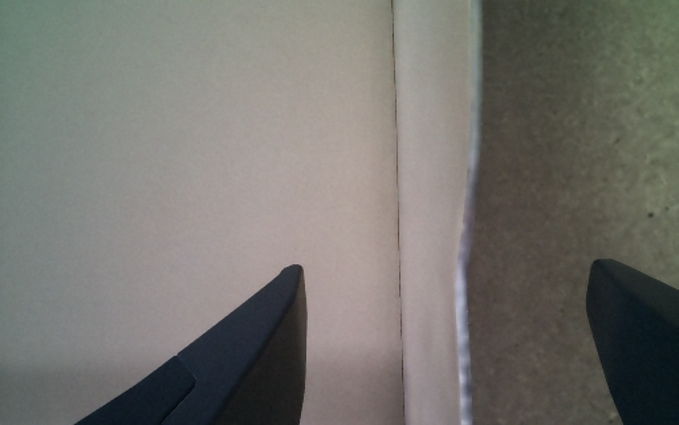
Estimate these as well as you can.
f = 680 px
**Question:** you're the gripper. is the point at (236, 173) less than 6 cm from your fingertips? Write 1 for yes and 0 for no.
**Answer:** 0

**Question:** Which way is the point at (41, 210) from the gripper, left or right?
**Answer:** left

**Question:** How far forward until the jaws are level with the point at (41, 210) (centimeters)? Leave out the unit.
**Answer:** 8.8

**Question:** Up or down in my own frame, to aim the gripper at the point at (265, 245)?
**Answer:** down

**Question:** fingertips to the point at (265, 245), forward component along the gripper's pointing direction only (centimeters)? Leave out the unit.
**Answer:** 8.5

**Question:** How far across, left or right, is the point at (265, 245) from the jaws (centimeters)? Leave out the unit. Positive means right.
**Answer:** -4.4

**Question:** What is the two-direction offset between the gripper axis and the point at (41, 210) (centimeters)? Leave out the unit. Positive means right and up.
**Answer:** -11.1, -2.7

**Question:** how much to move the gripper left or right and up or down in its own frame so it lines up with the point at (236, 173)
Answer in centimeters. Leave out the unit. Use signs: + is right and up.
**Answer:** -5.2, -1.5

